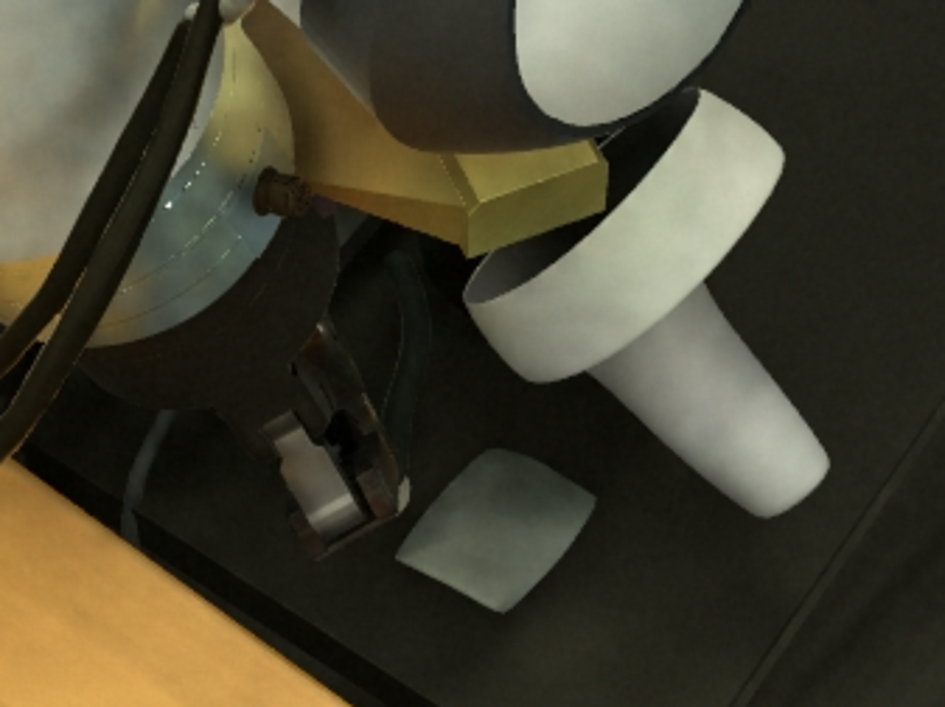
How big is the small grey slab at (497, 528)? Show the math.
Physical span ≈ 4.0 cm
Edges: (443, 492), (552, 565)
Span in pixels = √((552 - 443)² + (565 - 492)²) = 131 px
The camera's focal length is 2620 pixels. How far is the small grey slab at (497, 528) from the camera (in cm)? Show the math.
Distance = focal length × physical span / span in pixels = 2620 × 4.0 / 131 = 80.0 cm
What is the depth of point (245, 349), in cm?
62.5
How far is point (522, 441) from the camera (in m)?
0.80
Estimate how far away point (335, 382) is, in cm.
70.5
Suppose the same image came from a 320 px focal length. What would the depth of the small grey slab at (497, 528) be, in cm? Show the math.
Distance = focal length × physical span / span in pixels = 320 × 4.0 / 131 = 9.8 cm
